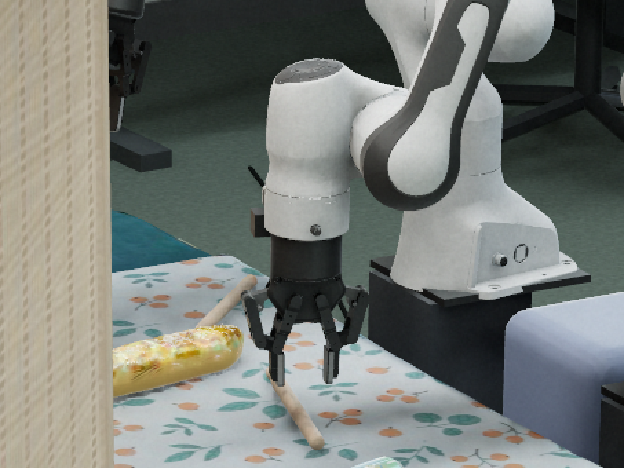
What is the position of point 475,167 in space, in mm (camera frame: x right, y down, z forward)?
(190, -77, 4919)

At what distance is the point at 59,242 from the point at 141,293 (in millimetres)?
1438

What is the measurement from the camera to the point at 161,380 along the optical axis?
4620 millimetres

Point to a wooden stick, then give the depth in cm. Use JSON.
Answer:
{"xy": [284, 392], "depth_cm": 458.0}

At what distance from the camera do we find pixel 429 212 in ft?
16.20

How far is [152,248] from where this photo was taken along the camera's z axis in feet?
16.75

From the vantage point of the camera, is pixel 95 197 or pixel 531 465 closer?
pixel 95 197

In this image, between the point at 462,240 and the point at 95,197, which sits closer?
the point at 95,197

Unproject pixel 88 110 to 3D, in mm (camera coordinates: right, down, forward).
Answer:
(-187, -104, 3562)

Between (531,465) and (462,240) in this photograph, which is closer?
(531,465)

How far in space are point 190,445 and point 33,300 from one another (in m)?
1.05

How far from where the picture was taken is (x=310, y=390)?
4633mm

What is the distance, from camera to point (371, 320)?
5.05 m

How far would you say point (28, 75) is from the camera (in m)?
3.37

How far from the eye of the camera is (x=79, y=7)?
350.9 centimetres

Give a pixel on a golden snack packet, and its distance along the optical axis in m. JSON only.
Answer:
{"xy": [145, 358], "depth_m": 4.610}

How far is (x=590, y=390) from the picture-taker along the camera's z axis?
186.49 inches

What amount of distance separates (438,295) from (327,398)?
0.36m

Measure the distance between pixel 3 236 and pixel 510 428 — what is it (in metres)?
1.29
